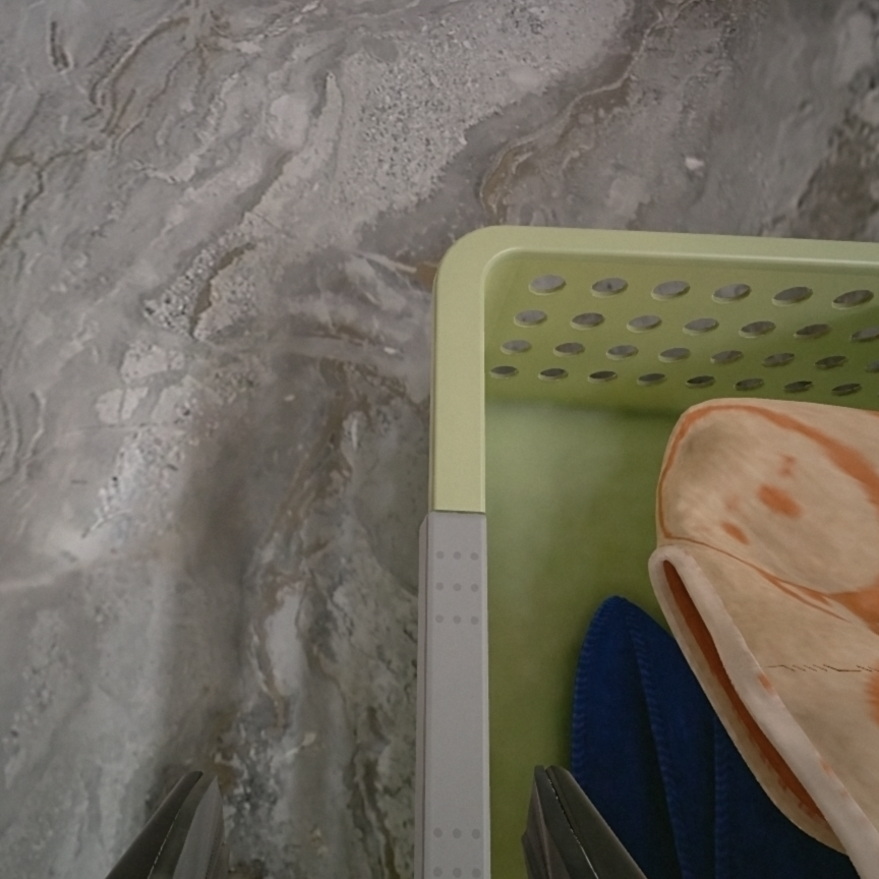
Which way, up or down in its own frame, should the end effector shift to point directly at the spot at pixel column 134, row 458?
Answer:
down
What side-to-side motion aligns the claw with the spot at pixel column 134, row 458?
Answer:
7.6 cm to the left
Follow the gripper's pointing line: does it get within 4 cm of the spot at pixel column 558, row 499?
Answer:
nope
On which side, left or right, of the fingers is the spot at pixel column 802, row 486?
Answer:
right
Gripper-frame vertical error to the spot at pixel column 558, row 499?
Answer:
3.4 cm down
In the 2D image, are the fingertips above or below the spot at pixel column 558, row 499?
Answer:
below
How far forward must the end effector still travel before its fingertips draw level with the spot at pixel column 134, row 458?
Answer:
13.8 cm
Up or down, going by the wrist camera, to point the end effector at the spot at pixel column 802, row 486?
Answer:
up
